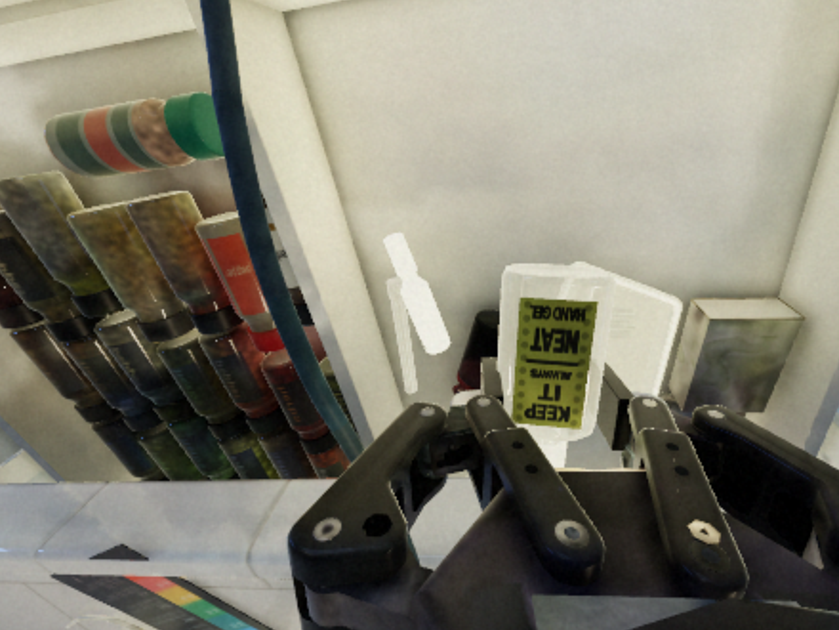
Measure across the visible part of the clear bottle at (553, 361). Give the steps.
True span ~ 7.3 cm
Edge pixels: (549, 444), (559, 265)
Span in the image = sqrt((559 - 549)**2 + (444 - 265)**2) = 179 px
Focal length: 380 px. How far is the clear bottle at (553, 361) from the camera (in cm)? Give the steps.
Depth = focal length * true span / span in the image = 380 * 7.3 / 179 = 15.5 cm
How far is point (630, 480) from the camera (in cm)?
9.5
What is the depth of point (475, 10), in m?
0.232
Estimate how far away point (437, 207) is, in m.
0.295
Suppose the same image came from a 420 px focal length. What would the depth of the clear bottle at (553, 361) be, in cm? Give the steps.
Depth = focal length * true span / span in the image = 420 * 7.3 / 179 = 17.1 cm
